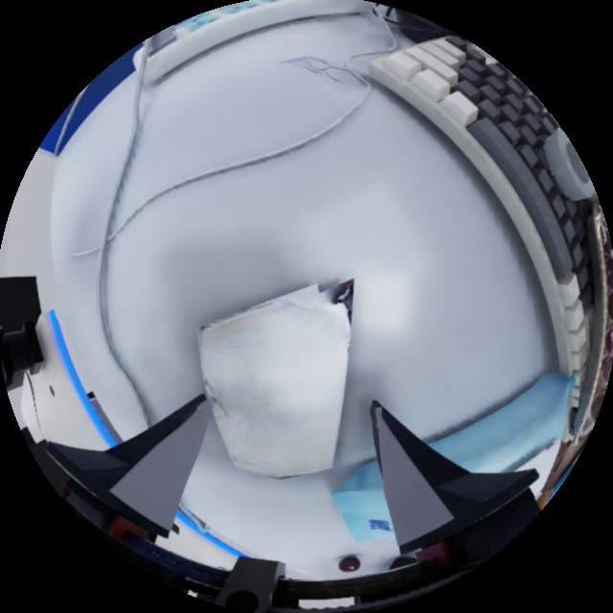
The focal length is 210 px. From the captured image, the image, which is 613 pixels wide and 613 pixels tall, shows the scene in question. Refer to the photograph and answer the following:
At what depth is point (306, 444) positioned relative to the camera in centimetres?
10.7

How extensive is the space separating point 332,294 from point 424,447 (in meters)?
0.074

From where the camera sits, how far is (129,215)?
4.04 inches

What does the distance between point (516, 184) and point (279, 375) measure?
177mm

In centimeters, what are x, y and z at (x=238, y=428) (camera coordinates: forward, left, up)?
(10.6, 3.9, -7.1)

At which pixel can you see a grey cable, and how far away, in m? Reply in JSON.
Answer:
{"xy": [133, 386], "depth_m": 0.114}

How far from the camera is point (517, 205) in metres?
0.074

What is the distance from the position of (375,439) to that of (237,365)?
7.6cm

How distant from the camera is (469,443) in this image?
0.296 feet

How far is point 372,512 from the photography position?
0.300 ft

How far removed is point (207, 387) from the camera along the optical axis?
102mm

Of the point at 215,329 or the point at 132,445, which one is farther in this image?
the point at 215,329

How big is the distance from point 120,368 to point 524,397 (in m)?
0.314

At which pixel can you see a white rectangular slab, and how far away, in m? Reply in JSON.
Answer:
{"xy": [268, 423], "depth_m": 0.105}

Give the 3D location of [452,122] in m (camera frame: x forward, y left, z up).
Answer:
(0.073, -0.088, 0.111)

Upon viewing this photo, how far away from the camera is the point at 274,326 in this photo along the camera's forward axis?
0.093 meters

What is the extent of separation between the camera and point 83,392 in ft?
0.546

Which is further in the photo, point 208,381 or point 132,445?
point 208,381

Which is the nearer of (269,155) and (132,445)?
(132,445)
